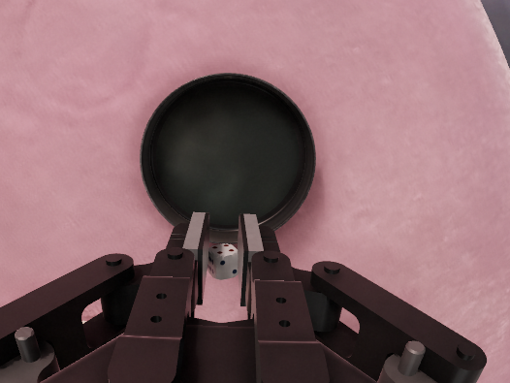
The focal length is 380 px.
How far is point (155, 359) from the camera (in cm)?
6.4
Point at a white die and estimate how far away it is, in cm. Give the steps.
Position in the image: (222, 266)
Edge pixels: (223, 243), (223, 279)
Apparent size = 279 - 243 = 36 px
Physical size ≈ 1.6 cm
Distance = focal length × physical size / apparent size = 380 × 1.6 / 36 = 16.9 cm
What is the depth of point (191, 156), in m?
0.183
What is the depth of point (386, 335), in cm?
8.8
